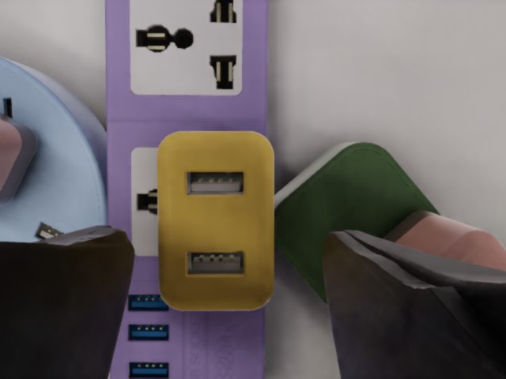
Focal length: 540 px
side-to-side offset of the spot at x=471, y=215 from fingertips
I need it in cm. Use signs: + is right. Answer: 9
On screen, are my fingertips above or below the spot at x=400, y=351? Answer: above
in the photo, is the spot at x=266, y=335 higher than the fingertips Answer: no
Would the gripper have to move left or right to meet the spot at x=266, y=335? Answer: right
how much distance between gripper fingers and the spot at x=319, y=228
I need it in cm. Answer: 5
